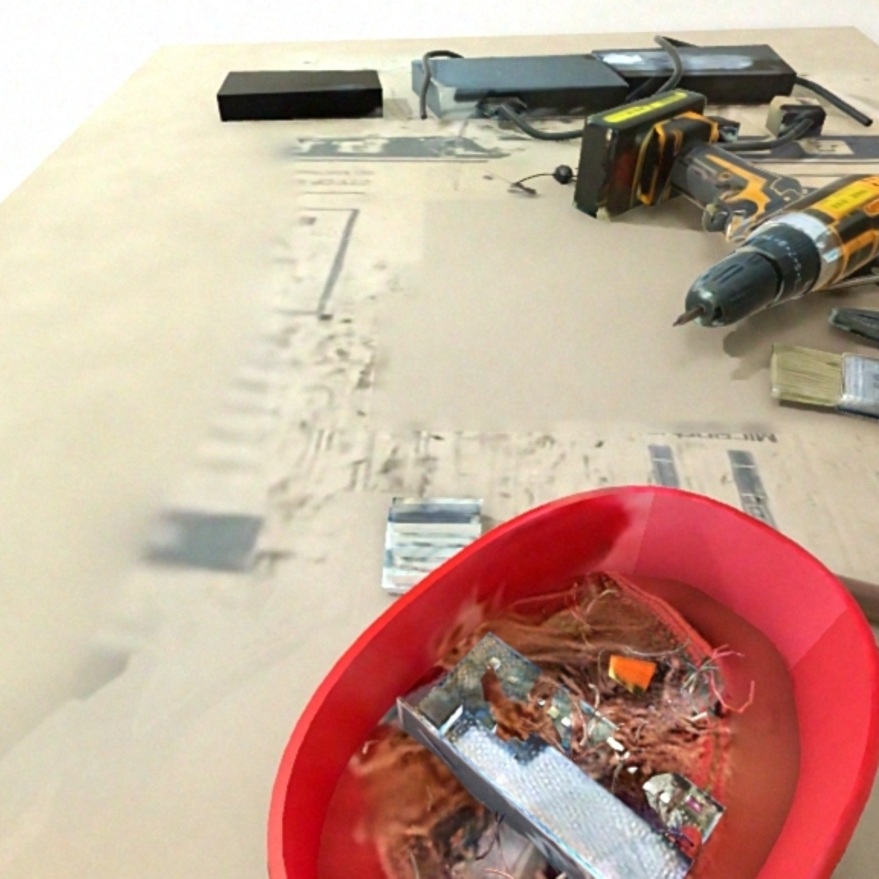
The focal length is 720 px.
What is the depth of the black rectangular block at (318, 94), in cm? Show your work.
Physical size ≈ 20.9 cm
Edge pixels: (217, 96), (382, 94)
Apparent size = √((382 − 217)² + (96 − 94)²) = 165 px
Depth = focal length × physical size ÷ apparent size = 720 × 20.9 ÷ 165 = 91.2 cm
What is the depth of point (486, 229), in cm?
66.1
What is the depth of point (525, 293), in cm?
57.7
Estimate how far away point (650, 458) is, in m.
0.433
